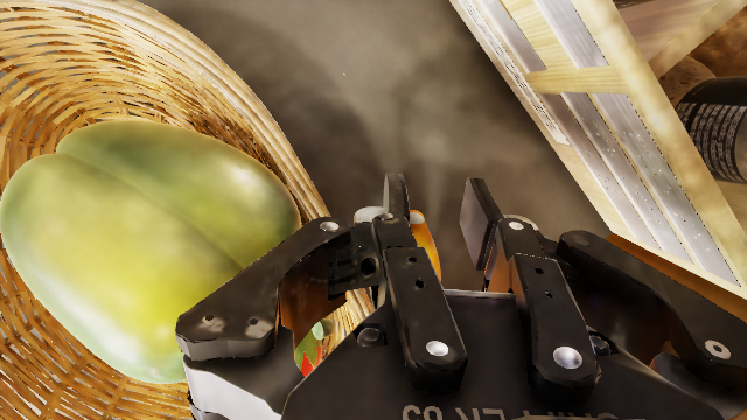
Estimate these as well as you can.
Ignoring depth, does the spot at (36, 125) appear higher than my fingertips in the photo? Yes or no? Yes.
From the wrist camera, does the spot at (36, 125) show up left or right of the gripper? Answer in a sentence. The spot at (36, 125) is positioned to the gripper's left.
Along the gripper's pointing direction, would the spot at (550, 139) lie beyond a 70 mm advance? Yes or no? No
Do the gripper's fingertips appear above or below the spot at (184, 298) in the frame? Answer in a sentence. In the frame, the gripper's fingertips are above the spot at (184, 298).
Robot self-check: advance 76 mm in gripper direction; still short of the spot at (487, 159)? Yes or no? No
